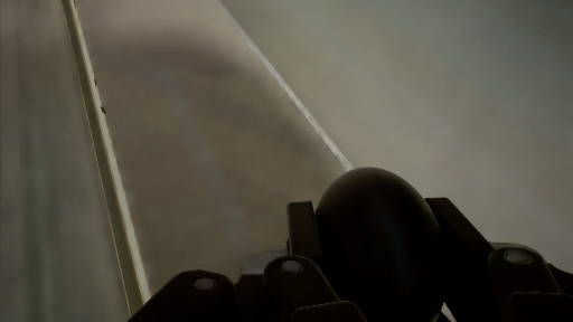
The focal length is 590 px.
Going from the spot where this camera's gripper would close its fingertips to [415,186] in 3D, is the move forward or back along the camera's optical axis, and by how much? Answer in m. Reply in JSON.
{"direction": "forward", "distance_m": 0.110}

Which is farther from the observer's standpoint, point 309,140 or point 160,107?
point 160,107

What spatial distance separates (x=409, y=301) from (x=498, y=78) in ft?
0.897

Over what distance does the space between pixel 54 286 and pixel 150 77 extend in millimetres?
130

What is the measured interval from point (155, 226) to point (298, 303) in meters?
0.142

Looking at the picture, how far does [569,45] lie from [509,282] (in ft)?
1.141

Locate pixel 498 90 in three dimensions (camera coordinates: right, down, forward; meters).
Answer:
(0.130, -0.043, 0.358)

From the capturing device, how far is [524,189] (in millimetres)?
280

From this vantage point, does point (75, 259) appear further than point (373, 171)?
Yes

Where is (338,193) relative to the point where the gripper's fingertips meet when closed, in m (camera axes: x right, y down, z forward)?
(-0.010, -0.011, -0.017)

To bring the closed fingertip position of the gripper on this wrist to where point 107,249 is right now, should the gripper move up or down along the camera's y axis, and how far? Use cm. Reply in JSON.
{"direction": "down", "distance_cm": 2.5}

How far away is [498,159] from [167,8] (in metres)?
0.258

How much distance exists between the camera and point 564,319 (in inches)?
3.80

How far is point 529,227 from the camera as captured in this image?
0.259m

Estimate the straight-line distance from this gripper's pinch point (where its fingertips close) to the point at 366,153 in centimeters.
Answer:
13.5

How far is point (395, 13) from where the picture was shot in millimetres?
453

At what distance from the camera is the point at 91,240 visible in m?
0.304

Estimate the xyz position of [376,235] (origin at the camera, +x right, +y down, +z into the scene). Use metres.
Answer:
(0.021, 0.018, 0.139)

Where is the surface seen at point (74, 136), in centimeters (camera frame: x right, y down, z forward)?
(-13.8, -1.6, 38.1)

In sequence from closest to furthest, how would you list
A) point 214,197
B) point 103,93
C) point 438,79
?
point 214,197 < point 103,93 < point 438,79

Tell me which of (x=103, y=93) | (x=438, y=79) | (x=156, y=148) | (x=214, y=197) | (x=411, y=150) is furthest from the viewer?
(x=438, y=79)

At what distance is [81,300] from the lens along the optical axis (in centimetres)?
27.2

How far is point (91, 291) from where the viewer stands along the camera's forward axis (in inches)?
10.90

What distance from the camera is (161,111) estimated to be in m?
0.312

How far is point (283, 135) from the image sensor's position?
0.964ft

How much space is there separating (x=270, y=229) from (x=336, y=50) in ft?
0.645

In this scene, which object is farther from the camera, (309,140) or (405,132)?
(405,132)
